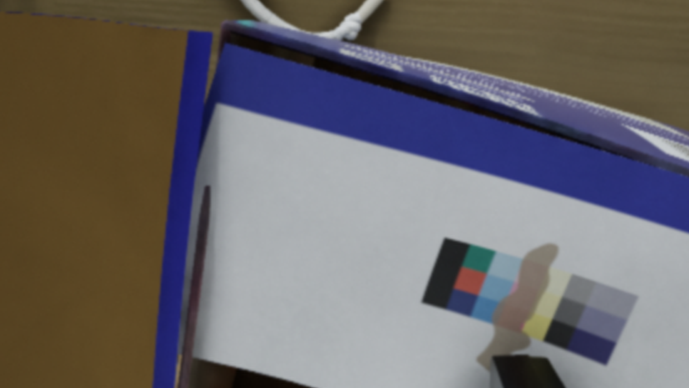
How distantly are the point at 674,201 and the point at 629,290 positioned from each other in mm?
19

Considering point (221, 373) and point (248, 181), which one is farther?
point (221, 373)

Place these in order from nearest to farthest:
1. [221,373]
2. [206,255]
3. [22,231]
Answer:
[22,231] < [206,255] < [221,373]

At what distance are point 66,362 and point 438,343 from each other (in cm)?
7.2

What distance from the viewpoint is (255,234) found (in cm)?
17.0

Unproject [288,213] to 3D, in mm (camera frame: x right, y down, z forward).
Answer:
(-11, 4, 169)

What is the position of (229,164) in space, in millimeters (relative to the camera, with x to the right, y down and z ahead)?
(-22, -6, 167)

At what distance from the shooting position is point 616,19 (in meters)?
0.383

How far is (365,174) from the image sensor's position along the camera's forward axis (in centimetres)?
16.5

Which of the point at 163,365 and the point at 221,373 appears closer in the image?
the point at 163,365

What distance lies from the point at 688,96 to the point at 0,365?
32.7 cm

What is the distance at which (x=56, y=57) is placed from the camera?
143 millimetres

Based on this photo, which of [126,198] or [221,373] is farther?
[221,373]

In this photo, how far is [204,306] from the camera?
17.5 centimetres

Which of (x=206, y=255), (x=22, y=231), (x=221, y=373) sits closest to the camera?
(x=22, y=231)

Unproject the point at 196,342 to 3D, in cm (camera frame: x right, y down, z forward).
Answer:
(-3.0, 3.0, 17.6)

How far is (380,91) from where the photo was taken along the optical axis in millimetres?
161

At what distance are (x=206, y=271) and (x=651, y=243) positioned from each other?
3.44 inches

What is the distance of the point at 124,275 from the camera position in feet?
0.530

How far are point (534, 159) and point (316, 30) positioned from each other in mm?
239

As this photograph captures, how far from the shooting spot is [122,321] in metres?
0.164

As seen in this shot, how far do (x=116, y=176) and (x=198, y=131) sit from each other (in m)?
0.017

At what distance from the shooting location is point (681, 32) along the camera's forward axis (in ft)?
1.258
